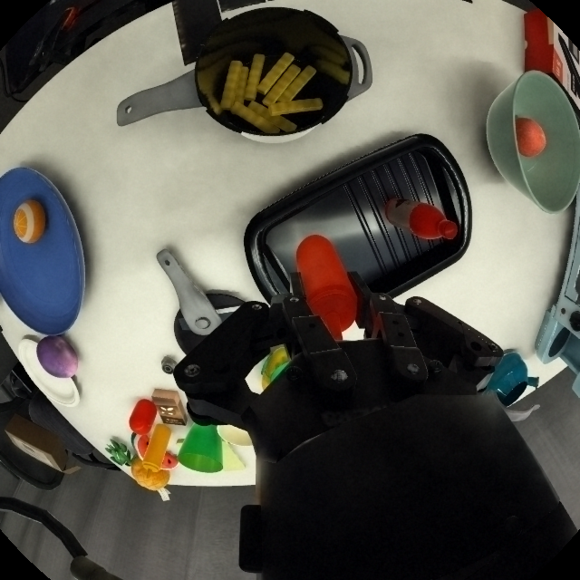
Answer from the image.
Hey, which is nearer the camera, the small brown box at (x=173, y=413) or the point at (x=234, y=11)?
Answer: the point at (x=234, y=11)
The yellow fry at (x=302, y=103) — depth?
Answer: 19.7 cm
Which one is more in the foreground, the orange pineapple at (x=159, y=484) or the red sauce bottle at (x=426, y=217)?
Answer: the red sauce bottle
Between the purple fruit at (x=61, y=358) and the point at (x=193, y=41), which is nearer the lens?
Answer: the point at (x=193, y=41)
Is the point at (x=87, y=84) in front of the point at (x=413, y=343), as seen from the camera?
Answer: no
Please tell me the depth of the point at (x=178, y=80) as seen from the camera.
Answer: 13.8 cm
